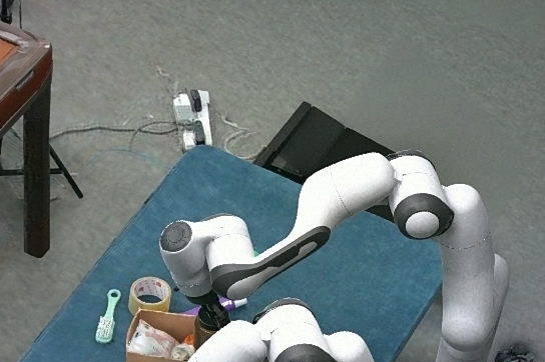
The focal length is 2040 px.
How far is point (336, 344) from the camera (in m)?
3.79
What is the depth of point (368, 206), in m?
4.06
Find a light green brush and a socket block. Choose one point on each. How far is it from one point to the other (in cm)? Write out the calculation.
Light green brush: pixel (104, 329), depth ≈ 457.0 cm
Socket block: pixel (198, 135), depth ≈ 611.5 cm
Gap in the image plane ≈ 52.8 cm
Depth gap = 611.5 - 457.0 = 154.5 cm
Total distance = √(gap in the image plane² + depth gap²) = √(52.8² + 154.5²) = 163.3 cm
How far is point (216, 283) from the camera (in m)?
4.05
